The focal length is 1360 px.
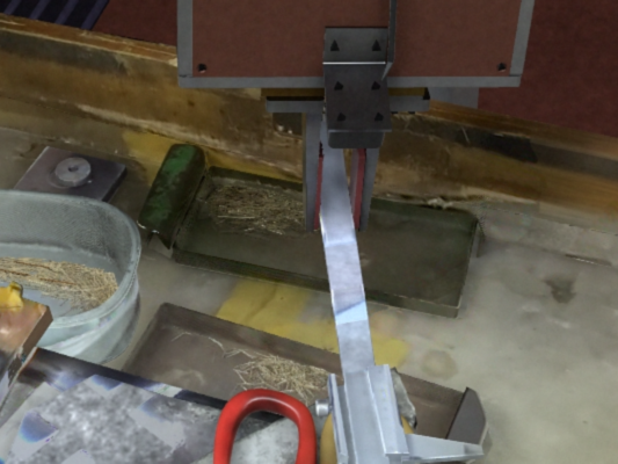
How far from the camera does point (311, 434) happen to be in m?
0.631

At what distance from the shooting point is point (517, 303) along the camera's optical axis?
903 millimetres

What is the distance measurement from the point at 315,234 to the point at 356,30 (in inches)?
14.65

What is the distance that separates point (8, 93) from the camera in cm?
99.8

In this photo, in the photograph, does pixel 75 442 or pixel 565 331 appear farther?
pixel 565 331

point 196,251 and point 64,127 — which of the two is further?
point 64,127

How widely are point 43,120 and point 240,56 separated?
449 millimetres

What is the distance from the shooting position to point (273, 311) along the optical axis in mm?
898

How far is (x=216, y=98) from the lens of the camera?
938mm

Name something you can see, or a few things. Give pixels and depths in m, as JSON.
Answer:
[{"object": "scissors", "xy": [289, 405], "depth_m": 0.640}, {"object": "dark tray", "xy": [202, 231], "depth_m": 0.944}]

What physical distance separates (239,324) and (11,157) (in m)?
0.248

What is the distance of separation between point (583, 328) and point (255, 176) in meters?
0.250

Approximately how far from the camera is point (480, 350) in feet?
2.871

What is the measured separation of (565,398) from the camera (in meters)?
0.848

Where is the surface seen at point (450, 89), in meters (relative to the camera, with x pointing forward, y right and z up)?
(1.151, 0.119, 0.120)

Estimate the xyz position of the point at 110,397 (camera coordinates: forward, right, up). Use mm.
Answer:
(686, -100, -83)

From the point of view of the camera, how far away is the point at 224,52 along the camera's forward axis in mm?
585

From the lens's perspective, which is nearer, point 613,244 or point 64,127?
point 613,244
